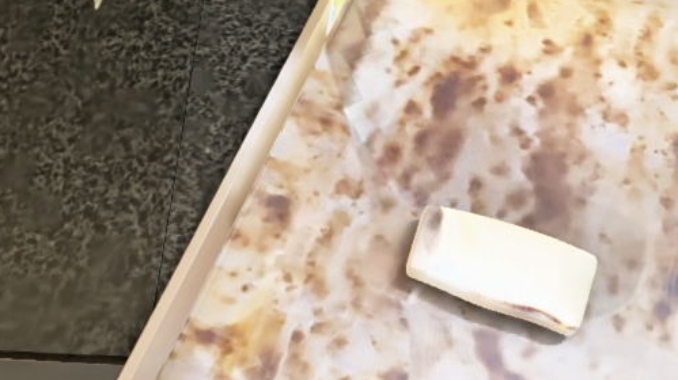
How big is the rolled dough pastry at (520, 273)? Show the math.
Actual span ≈ 12.6 cm
Endpoints: (414, 237), (588, 296)
Span in the image = √((588 − 414)² + (296 − 237)²) = 184 px
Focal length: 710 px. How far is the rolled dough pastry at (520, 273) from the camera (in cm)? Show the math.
Distance from the camera = focal length × actual span / span in the image = 710 × 12.6 / 184 = 48.6 cm
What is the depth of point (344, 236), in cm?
54.5
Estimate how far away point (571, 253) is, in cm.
50.8
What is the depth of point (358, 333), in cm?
50.5
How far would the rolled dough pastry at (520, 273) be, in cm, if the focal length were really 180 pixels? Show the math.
Distance from the camera = focal length × actual span / span in the image = 180 × 12.6 / 184 = 12.3 cm
